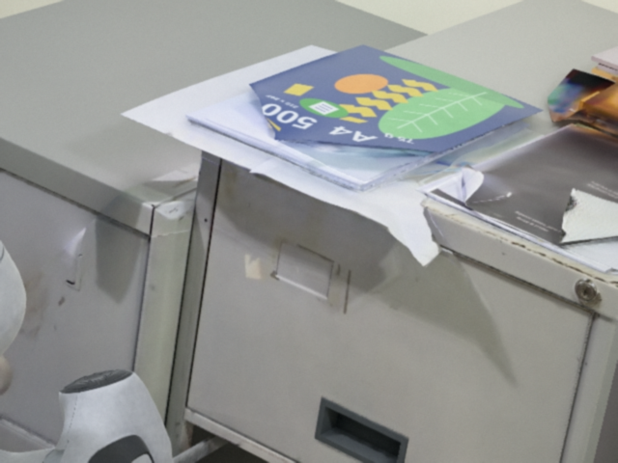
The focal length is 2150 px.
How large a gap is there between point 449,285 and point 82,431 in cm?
37.6

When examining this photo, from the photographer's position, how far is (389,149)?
210.6 cm

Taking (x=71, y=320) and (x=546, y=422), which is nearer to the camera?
(x=546, y=422)

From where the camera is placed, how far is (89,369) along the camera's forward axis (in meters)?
2.287

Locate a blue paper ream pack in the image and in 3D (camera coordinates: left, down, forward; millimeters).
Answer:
(340, 86), at (-32, -150, 2216)

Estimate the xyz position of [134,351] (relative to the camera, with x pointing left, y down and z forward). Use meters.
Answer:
(0.182, 0.125, 2.241)

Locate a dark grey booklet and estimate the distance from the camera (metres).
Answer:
(576, 204), 1.982 metres

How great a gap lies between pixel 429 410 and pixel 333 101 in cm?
33.1

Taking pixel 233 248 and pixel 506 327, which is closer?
pixel 506 327

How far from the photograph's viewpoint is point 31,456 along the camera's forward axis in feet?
6.313

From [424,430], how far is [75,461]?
0.378m

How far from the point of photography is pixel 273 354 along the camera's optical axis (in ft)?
7.154

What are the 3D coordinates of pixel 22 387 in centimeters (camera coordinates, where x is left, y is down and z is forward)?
(31.3, 17.1, 235.2)

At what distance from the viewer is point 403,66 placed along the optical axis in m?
2.310

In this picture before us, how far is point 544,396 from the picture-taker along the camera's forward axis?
78.80 inches

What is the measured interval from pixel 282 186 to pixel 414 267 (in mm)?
164

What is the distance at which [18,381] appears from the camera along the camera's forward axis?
2.353 meters

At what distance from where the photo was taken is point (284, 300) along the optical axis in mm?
2153
